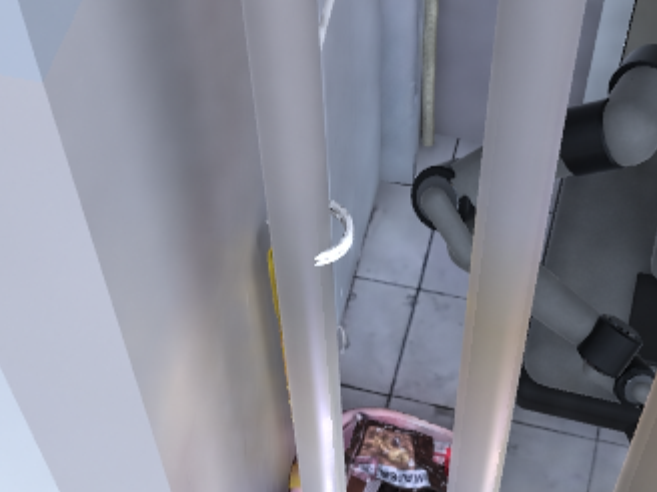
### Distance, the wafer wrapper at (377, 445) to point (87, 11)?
126 cm

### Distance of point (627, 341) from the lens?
164 cm

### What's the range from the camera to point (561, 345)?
193 cm

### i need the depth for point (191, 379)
129 cm

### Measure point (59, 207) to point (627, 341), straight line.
93 cm

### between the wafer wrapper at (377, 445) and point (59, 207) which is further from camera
the wafer wrapper at (377, 445)

